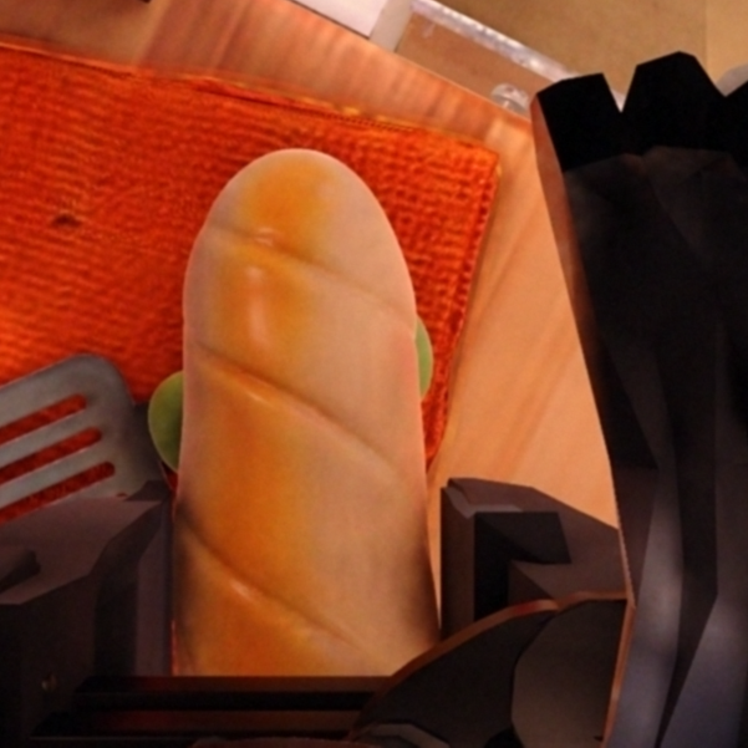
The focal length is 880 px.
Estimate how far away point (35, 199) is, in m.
0.146
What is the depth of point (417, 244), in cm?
14.8
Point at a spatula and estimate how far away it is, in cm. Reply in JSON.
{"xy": [106, 411], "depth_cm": 14.6}
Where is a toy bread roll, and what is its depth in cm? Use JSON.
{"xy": [305, 314], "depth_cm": 10.0}
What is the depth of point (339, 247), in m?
0.103
